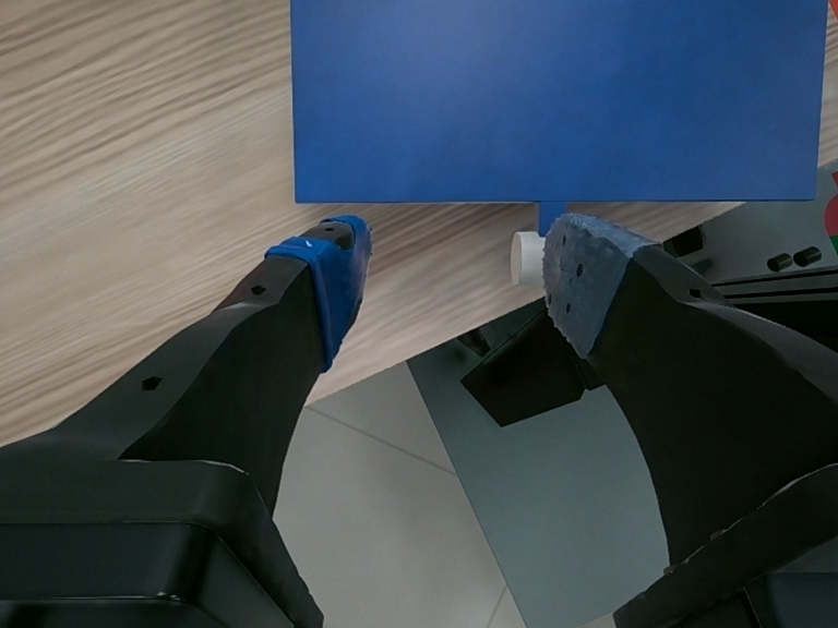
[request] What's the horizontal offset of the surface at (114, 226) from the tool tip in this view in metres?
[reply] left 0.132
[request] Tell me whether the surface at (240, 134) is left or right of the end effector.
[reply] left
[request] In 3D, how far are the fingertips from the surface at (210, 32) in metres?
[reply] 0.149
